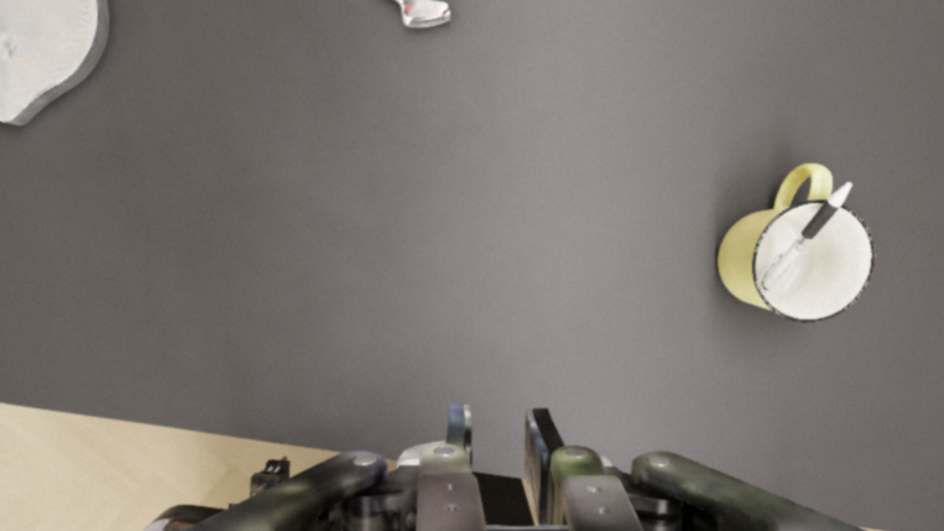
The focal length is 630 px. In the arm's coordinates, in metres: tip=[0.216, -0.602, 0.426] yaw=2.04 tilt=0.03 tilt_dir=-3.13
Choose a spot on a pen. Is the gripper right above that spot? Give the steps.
Pen: pixel (785, 263)
Where the gripper would land: (467, 305)
Offset right in the picture ≈ 0.265 m
Offset up in the picture ≈ 0.039 m
Picture right, in the arm's axes = (cos(yaw), sin(yaw)) = (cos(2.04), sin(2.04)) = (-0.452, 0.892)
Picture up, in the arm's axes = (-sin(yaw), cos(yaw)) = (-0.892, -0.452)
Move = offset right × picture right + offset up × picture up = 0.265 × (-0.452, 0.892) + 0.039 × (-0.892, -0.452) = (-0.155, 0.219) m
Goal = tip + move = (0.216, -0.602) + (-0.155, 0.219) = (0.061, -0.383) m
Length of the move = √((-0.155)² + 0.219²) = 0.268 m
Lined up (within 0.02 m)? 0.268 ≥ 0.02, so no
